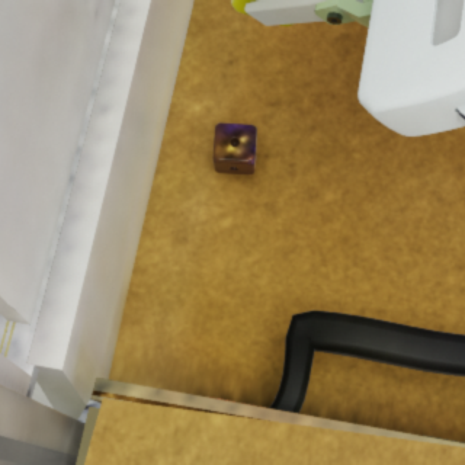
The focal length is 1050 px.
gripper opening for the dark brown block located at (237, 159) (centimeters): 3.8
closest between the black drawer handle and the dark brown block located at (237, 159): black drawer handle
